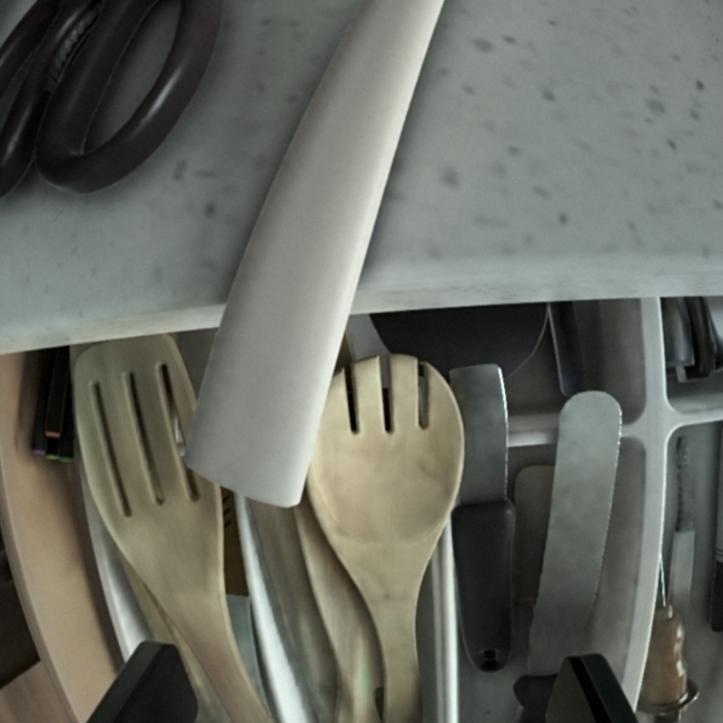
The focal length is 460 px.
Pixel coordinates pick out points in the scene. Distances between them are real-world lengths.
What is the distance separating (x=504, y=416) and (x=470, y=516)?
1.87 inches

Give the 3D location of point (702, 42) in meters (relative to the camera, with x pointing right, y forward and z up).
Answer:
(0.080, 0.069, 0.078)

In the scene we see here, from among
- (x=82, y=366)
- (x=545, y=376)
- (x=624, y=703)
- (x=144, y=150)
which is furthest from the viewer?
(x=545, y=376)

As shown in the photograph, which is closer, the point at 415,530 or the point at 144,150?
the point at 144,150

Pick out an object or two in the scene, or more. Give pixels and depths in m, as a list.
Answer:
- wooden slotted turner [172, 533]: 0.175 m
- wooden slotted spoon [380, 486]: 0.173 m

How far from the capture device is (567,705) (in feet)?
0.188

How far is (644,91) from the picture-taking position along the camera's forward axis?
2.84 inches

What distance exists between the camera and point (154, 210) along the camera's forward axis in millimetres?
88

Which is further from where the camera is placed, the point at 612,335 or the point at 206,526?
the point at 612,335

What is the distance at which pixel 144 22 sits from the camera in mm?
91

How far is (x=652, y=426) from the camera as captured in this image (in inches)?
6.67

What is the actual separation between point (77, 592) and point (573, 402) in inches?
11.24

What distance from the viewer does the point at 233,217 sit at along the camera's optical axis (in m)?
0.085

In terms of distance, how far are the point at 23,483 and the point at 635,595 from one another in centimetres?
31.0

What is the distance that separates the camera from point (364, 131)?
0.070 m

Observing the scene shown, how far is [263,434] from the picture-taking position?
7.6 cm

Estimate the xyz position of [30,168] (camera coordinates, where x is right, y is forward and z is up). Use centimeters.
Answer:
(-9.2, 9.6, 5.2)

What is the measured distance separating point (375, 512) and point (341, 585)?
44mm
